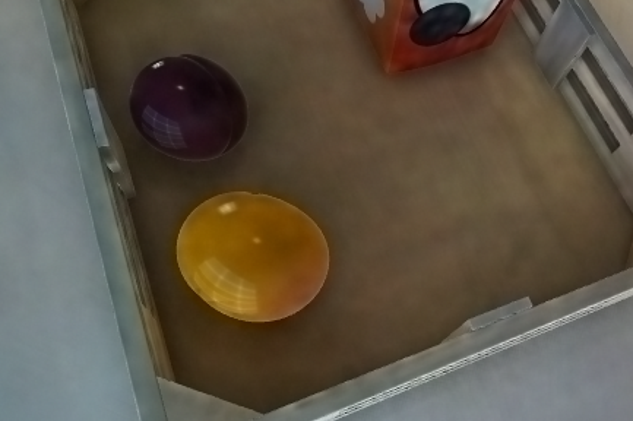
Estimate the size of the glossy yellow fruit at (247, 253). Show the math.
Physical span ≈ 6.3 cm
Opposite edges: (184, 222), (320, 290)
Span in the image = √((320 − 184)² + (290 − 222)²) = 152 px
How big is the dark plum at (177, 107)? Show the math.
Physical span ≈ 5.3 cm
Opposite edges: (129, 107), (248, 107)
Span in the image = 248 − 129 = 119 px
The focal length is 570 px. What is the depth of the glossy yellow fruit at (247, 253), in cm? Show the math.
Depth = focal length × physical span ÷ span in the image = 570 × 6.3 ÷ 152 = 23.6 cm
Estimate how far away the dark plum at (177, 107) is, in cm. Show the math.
Depth = focal length × physical span ÷ span in the image = 570 × 5.3 ÷ 119 = 25.4 cm
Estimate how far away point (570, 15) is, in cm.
32.9
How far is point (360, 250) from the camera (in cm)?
29.4
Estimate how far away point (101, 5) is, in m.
0.326
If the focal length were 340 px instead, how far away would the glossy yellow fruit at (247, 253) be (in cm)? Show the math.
Depth = focal length × physical span ÷ span in the image = 340 × 6.3 ÷ 152 = 14.1 cm
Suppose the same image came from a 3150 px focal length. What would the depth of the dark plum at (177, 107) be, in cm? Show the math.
Depth = focal length × physical span ÷ span in the image = 3150 × 5.3 ÷ 119 = 140.3 cm
